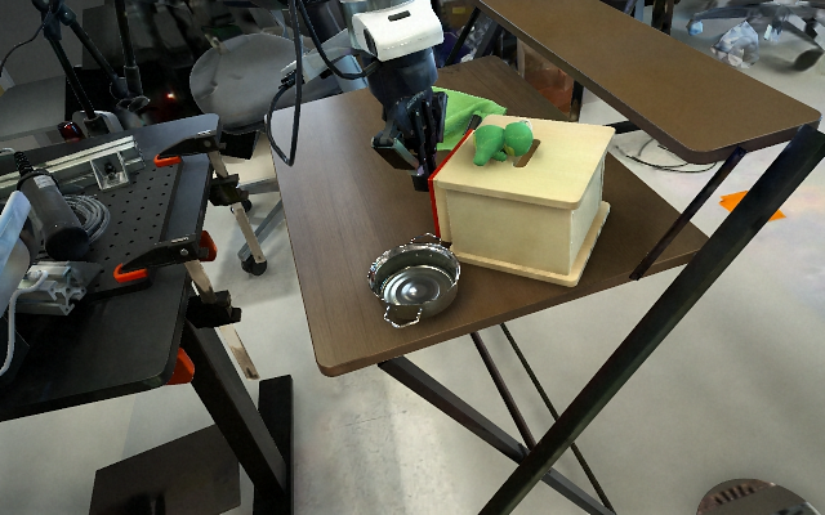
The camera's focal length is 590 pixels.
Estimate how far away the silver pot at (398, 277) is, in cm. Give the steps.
True size ≈ 9.7 cm
Edge pixels: (377, 296), (458, 261)
Size in pixels = √((458 − 377)² + (296 − 261)²) = 88 px
Depth = focal length × true size / size in pixels = 590 × 9.7 / 88 = 65.0 cm
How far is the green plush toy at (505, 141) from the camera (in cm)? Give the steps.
True size ≈ 6.1 cm
Edge pixels: (474, 146), (533, 138)
Size in pixels = √((533 − 474)² + (146 − 138)²) = 60 px
Depth = focal length × true size / size in pixels = 590 × 6.1 / 60 = 60.0 cm
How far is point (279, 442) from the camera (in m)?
1.313
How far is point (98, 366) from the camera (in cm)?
59.9
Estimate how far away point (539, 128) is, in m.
0.662
